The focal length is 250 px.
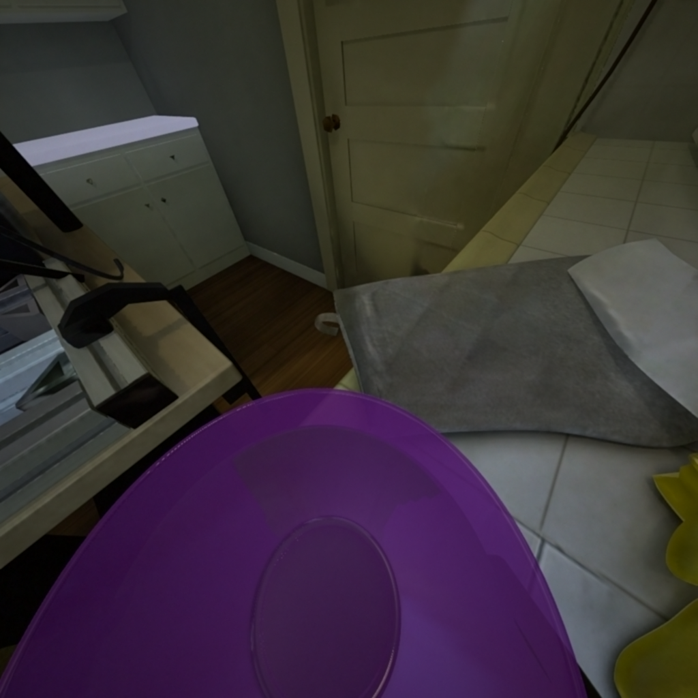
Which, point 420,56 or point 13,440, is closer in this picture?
point 13,440

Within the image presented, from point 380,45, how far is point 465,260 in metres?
1.033

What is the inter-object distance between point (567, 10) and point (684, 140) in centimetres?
38.2

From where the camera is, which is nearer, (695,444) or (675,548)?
(675,548)

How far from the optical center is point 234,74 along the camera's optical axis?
118.8cm

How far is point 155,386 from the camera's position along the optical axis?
19.5 centimetres

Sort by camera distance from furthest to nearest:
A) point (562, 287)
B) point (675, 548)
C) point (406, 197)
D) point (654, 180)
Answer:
1. point (406, 197)
2. point (654, 180)
3. point (562, 287)
4. point (675, 548)

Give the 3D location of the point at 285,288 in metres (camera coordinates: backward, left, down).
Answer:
(-1.875, 0.480, -0.454)

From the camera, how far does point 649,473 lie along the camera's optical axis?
6.38 inches

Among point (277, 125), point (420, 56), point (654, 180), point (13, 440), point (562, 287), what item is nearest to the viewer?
point (13, 440)

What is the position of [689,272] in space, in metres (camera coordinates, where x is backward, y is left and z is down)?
(-0.247, -0.338, -0.076)

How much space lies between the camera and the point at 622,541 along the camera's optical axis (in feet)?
0.466

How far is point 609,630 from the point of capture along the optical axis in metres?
0.122

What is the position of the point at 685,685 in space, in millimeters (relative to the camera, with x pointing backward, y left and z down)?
(-99, -134, 134)

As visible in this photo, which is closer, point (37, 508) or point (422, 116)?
point (37, 508)

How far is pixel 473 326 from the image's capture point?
0.213 m

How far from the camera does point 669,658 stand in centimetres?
10.6

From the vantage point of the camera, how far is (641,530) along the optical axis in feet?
0.474

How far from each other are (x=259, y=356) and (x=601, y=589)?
149.3 centimetres

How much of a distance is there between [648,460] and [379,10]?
4.175 ft

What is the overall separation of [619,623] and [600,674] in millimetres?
24

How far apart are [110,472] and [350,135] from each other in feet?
4.416

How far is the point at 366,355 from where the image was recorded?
184 mm
